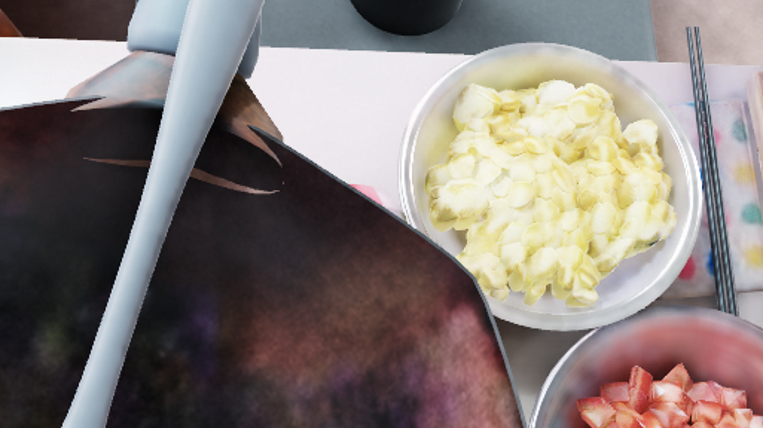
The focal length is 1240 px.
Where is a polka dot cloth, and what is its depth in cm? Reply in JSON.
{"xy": [735, 196], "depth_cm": 76.4}
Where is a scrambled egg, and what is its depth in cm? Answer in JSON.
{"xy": [491, 112], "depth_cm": 71.6}
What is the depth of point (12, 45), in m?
0.73
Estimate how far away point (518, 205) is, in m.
0.68
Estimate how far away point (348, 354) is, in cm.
49.3
